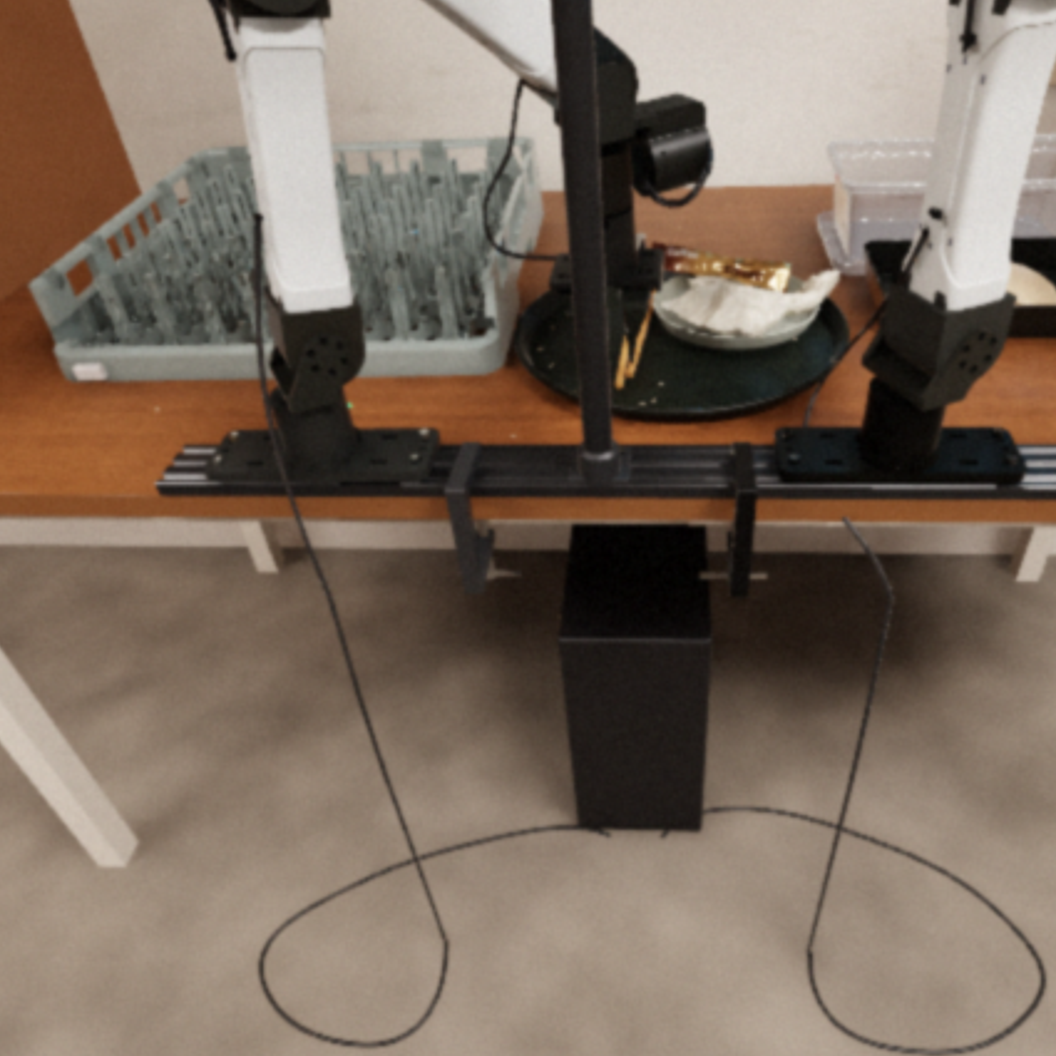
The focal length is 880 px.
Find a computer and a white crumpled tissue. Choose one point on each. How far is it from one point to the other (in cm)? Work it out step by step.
Computer: pixel (654, 684), depth ≈ 111.5 cm
White crumpled tissue: pixel (716, 304), depth ≈ 94.4 cm
Difference in the image plane ≈ 43.7 cm
Depth difference = 111.5 - 94.4 = 17.1 cm
Distance = √(difference in the image plane² + depth difference²) = √(43.7² + 17.1²) = 46.9 cm
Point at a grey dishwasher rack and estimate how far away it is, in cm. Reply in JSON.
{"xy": [152, 319], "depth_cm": 103.3}
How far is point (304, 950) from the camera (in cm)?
122.3
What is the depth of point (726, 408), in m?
0.817
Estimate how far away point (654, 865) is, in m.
1.296
